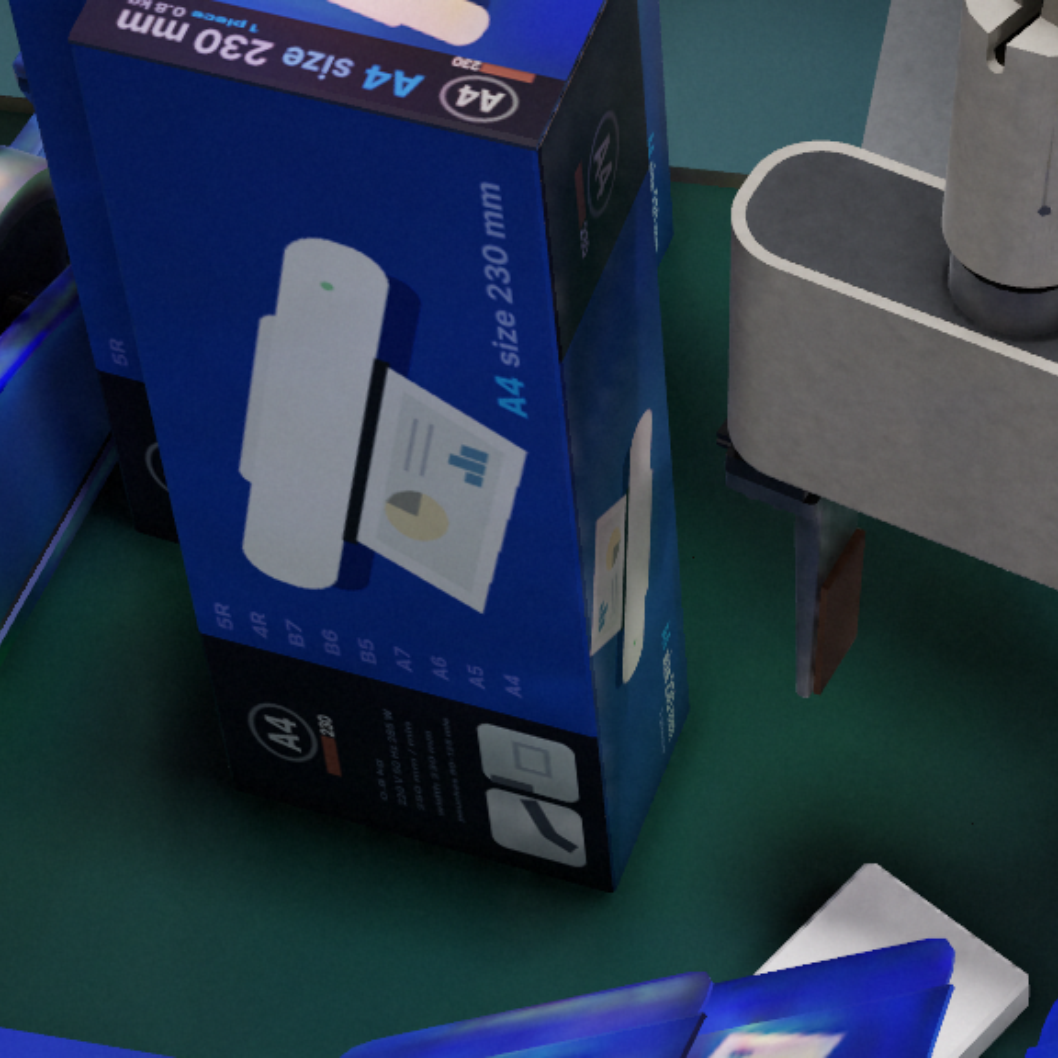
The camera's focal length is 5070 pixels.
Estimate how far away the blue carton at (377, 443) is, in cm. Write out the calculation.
Physical size ≈ 14.3 cm
Edge pixels: (162, 460), (668, 422)
Size in pixels = √((668 − 162)² + (460 − 422)²) = 507 px
Distance from the camera = focal length × physical size / size in pixels = 5070 × 14.3 / 507 = 143.0 cm
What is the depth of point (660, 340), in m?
1.421
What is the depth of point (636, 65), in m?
1.319
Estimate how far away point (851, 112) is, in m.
2.593
